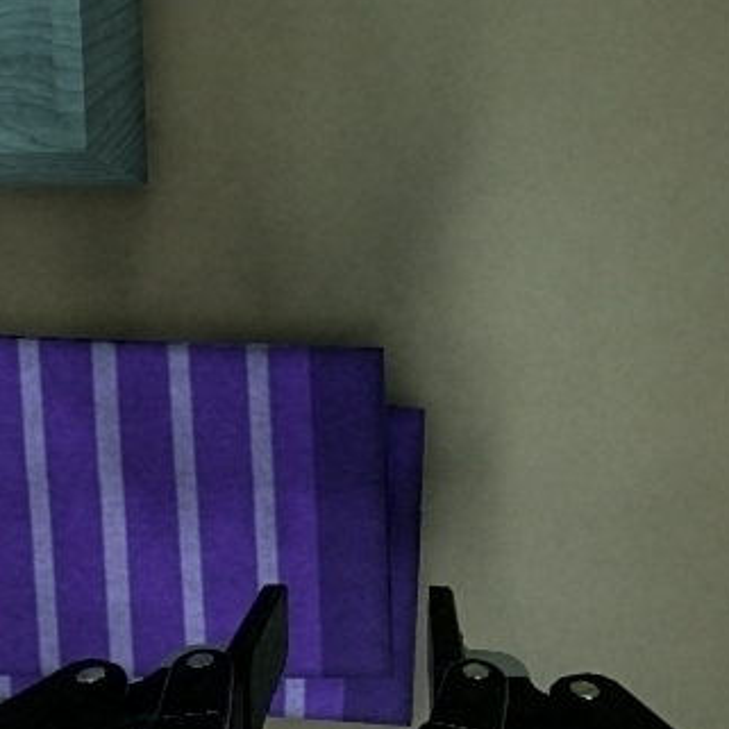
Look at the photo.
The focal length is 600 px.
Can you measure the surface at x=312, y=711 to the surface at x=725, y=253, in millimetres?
209

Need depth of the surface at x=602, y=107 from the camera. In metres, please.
0.194

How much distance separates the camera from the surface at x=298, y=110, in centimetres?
20.2

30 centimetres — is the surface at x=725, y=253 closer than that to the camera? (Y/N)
Y

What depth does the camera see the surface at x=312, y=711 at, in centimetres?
20.8

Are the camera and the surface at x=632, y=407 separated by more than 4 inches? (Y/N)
Y

